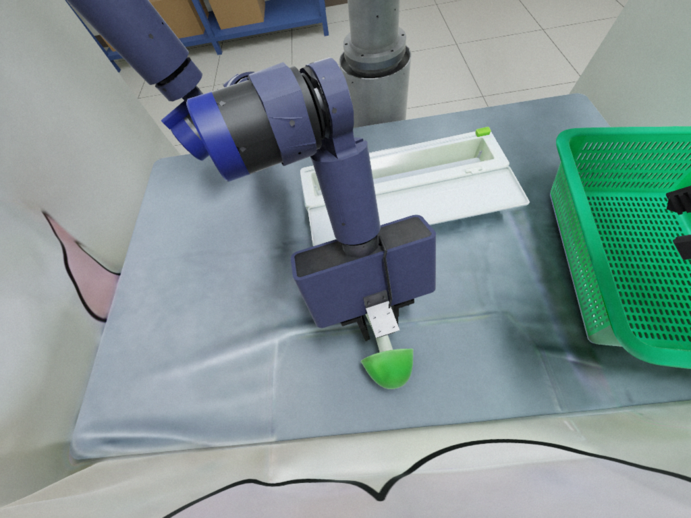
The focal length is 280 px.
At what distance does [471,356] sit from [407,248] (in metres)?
0.231

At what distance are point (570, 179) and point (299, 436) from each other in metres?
0.517

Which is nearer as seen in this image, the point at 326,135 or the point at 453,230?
the point at 326,135

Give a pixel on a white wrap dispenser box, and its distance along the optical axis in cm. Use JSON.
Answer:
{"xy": [482, 193], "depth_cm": 44.0}

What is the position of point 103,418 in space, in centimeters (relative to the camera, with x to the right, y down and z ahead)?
(-36.3, 24.0, 41.8)

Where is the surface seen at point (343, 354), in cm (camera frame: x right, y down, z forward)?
(-0.4, 14.5, 42.2)

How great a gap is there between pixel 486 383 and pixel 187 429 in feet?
1.401

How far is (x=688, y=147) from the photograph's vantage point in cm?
41.6

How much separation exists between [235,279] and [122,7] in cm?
37.6

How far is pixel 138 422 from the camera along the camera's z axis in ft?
1.348

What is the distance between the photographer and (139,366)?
0.447m

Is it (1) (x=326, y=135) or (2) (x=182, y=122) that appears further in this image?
(2) (x=182, y=122)

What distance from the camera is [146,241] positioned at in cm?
55.9

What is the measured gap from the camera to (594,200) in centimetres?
48.6

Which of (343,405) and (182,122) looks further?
(182,122)

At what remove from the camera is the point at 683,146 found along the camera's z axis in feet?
1.365

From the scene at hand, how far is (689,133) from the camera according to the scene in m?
0.402

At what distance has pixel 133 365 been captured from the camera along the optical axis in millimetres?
449
